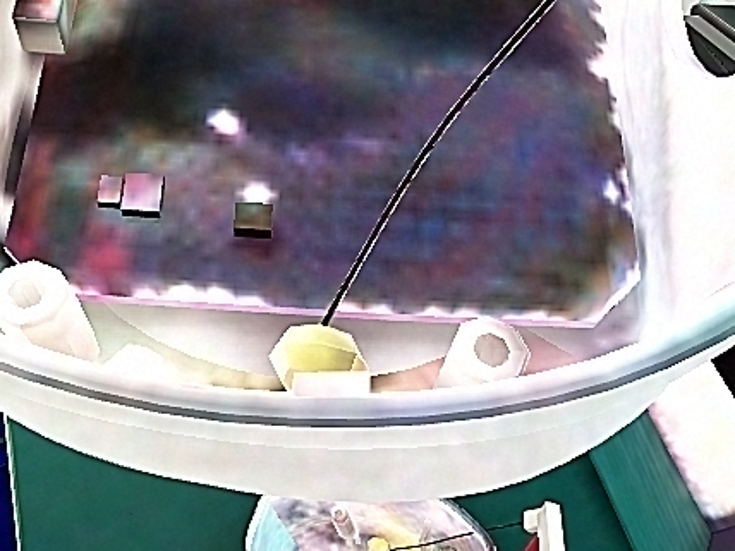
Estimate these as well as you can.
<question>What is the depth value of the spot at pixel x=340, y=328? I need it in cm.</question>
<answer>9.4 cm</answer>
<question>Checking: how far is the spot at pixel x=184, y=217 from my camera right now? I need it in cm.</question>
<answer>8.6 cm</answer>
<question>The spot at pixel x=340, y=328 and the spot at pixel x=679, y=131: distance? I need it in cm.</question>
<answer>3.5 cm</answer>
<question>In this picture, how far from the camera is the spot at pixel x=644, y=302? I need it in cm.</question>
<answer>8.9 cm</answer>
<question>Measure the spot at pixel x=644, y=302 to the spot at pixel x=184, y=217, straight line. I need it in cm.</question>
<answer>4.1 cm</answer>
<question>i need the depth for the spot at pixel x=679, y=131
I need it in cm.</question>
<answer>8.1 cm</answer>
